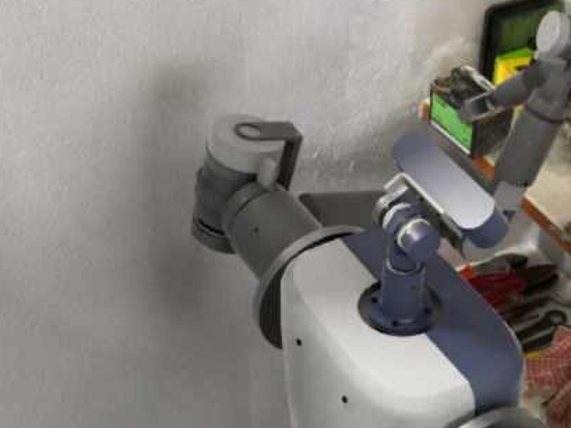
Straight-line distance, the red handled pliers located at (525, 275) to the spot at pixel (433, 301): 3.3 feet.
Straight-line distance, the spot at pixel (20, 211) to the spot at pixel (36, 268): 0.4 feet.
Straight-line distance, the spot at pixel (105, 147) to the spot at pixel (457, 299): 2.3 feet.
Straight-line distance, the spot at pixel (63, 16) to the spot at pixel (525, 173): 2.1 feet.
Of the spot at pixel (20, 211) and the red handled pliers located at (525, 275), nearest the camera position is the spot at pixel (20, 211).
